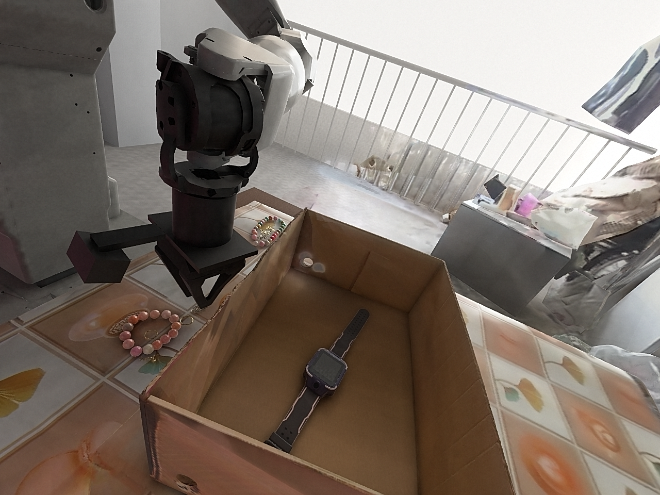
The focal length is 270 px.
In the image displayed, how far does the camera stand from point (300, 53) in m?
0.475

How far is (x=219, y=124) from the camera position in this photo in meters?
0.208

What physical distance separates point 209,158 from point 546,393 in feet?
1.834

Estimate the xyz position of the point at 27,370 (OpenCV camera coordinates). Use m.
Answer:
(-0.268, 0.109, 0.240)

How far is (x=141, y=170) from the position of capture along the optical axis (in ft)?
5.180

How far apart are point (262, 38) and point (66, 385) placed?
0.441 m

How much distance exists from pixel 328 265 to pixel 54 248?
22.09 inches

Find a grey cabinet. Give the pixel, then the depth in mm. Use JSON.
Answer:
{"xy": [507, 280], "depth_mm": 1498}

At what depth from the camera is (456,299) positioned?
1.075 ft

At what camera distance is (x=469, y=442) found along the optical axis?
0.215 m

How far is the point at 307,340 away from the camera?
13.87 inches

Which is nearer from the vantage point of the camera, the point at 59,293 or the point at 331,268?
the point at 331,268

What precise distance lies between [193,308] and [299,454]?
0.207m

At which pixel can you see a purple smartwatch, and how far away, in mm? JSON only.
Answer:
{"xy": [329, 365], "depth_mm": 313}

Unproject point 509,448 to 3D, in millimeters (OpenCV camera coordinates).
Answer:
(212, 237, 319)

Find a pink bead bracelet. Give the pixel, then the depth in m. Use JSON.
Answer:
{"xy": [150, 349], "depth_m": 0.278}

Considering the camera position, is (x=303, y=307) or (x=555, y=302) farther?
(x=555, y=302)

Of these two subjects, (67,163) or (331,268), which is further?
(67,163)

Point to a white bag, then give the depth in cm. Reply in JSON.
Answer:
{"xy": [570, 230], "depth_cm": 140.3}

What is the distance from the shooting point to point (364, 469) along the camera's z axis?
0.827 ft

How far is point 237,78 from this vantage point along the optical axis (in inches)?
8.38
